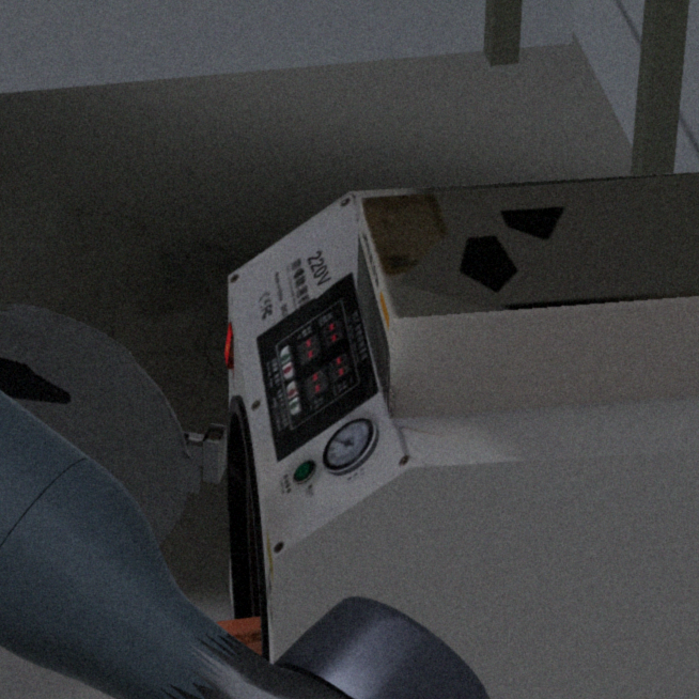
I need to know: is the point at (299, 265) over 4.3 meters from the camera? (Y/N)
N
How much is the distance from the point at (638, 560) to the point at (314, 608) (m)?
about 0.20 meters
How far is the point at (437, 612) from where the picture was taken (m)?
about 2.04 meters
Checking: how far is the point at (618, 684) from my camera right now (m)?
about 2.09 meters
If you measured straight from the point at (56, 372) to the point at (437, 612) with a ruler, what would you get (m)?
about 0.37 meters
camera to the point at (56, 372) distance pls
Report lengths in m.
about 2.26 meters
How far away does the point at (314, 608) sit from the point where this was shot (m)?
about 2.02 meters
